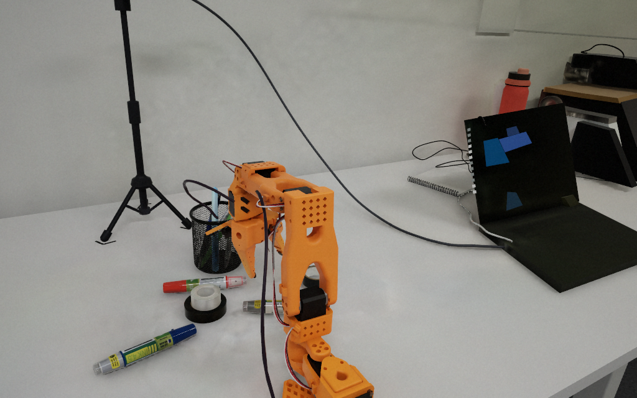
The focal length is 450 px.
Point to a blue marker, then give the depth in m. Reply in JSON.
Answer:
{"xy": [167, 338], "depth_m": 0.599}

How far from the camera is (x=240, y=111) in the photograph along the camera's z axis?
3.628 feet

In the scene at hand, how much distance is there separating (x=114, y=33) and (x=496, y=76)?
116.7 centimetres

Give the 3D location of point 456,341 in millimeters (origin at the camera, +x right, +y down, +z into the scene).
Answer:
(197, 204, 650)

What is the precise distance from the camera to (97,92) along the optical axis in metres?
0.937

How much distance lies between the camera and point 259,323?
0.664 metres

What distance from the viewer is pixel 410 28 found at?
1.267 m

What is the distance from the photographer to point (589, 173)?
4.408 ft

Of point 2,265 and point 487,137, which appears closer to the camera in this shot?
point 2,265

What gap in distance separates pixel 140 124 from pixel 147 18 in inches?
8.75

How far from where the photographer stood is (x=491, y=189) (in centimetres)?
100.0

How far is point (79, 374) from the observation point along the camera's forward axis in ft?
1.833

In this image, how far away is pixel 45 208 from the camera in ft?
3.171

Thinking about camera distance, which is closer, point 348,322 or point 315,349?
point 315,349

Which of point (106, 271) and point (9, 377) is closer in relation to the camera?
point (9, 377)

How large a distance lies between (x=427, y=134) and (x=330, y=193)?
1.038 m

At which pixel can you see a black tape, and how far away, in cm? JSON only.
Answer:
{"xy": [196, 314], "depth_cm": 65.2}

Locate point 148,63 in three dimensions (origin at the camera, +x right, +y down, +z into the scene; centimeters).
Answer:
(-36.0, -28.9, 96.5)

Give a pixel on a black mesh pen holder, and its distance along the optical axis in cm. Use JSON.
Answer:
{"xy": [232, 264], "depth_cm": 78.4}

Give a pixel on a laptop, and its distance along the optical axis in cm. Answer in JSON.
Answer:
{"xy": [527, 199], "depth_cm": 105.0}

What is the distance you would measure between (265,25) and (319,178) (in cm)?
41.6
